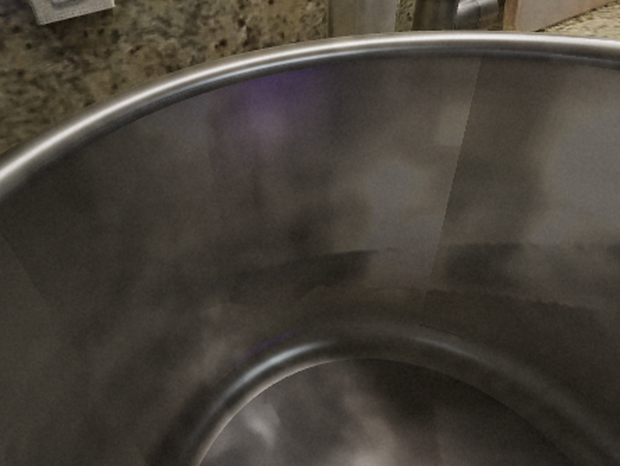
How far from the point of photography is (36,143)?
9.1 centimetres

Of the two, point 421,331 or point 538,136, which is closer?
point 538,136

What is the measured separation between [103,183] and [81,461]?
3.04 inches

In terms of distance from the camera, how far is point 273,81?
12.6 centimetres

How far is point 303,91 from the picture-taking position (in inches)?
5.19

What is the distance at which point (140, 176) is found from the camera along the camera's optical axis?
0.11 metres

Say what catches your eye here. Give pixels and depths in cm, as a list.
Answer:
- faucet [428,14]: 54.6 cm

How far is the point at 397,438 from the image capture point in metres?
0.18

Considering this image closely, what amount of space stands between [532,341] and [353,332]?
7.0 cm

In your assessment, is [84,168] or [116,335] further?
[116,335]

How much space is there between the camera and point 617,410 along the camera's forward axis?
17.2cm

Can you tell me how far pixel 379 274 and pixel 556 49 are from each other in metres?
0.10

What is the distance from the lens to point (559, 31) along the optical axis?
0.71 meters

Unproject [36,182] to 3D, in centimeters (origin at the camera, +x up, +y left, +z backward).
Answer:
(1.1, 5.9, -8.9)

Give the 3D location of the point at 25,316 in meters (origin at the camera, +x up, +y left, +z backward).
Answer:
(-0.018, 0.063, -0.092)

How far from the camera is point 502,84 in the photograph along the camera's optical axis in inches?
5.20

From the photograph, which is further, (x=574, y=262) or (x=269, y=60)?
(x=574, y=262)

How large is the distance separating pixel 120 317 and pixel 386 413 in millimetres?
116
